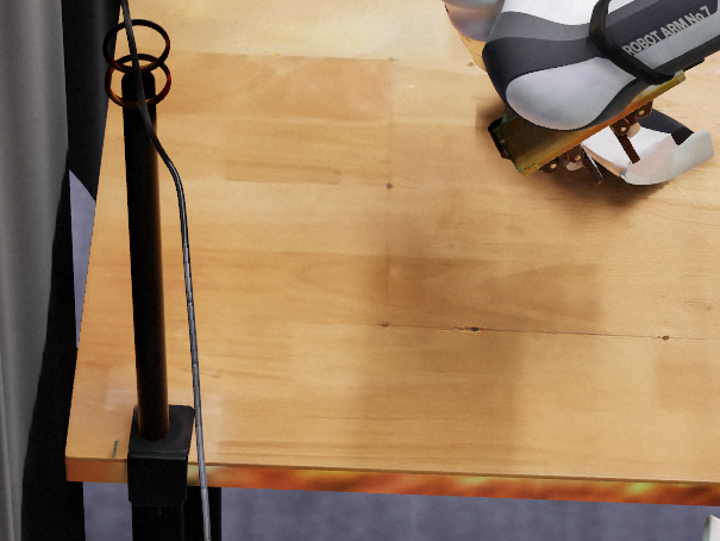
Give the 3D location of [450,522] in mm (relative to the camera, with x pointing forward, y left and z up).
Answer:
(3366, -97, -270)

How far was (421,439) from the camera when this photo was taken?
229.9cm

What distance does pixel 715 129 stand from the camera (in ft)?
8.347

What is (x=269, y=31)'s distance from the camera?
102.85 inches

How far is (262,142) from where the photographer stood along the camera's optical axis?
99.10 inches

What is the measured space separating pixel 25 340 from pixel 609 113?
58.8 cm

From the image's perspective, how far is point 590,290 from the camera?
2.411m

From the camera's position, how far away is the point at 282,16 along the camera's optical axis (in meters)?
2.627

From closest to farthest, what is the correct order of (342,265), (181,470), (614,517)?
(181,470) < (342,265) < (614,517)

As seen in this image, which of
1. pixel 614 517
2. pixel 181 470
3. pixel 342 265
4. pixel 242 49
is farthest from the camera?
pixel 614 517

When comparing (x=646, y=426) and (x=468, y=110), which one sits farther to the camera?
(x=468, y=110)

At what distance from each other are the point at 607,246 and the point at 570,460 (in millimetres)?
226

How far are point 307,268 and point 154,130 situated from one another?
0.445m

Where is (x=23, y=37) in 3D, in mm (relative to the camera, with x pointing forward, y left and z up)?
(2285, 246, 170)

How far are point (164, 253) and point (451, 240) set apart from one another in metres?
0.224

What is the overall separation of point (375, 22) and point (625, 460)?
0.515 metres

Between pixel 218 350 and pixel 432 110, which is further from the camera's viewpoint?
pixel 432 110

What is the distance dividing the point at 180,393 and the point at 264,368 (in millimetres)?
68

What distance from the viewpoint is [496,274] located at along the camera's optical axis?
242.0 cm

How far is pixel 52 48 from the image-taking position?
100.89 inches

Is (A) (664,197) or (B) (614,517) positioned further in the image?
(B) (614,517)

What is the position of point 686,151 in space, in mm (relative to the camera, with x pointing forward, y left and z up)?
(2494, -260, 94)

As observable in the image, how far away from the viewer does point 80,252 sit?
11.931 ft
